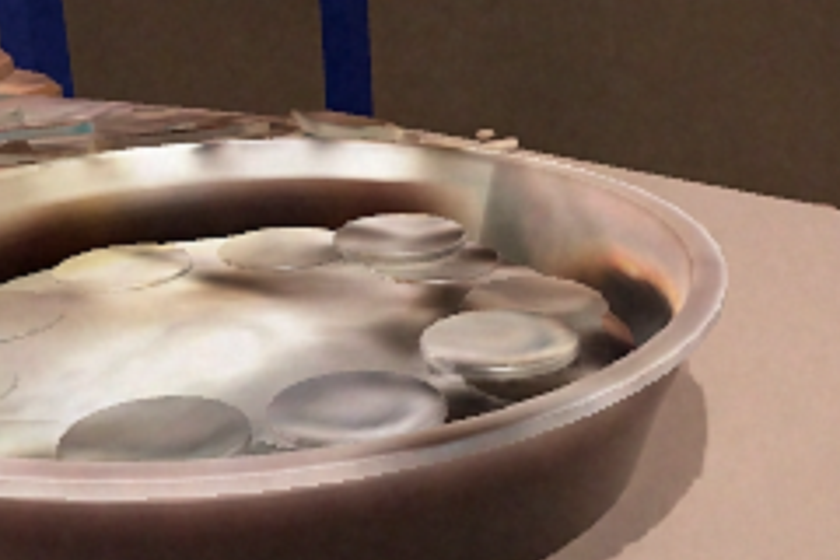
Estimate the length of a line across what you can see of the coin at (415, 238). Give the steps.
Real span ≈ 2.5 cm
Opposite edges: (333, 238), (468, 238)
Apparent span = 468 - 333 = 135 px
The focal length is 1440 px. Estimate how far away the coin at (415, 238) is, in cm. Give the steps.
Distance = focal length · real span / apparent span = 1440 · 2.5 / 135 = 26.7 cm
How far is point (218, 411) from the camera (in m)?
0.20
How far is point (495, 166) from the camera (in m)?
0.28
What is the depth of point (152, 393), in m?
0.21
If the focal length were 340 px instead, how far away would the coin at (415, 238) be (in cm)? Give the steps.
Distance = focal length · real span / apparent span = 340 · 2.5 / 135 = 6.3 cm
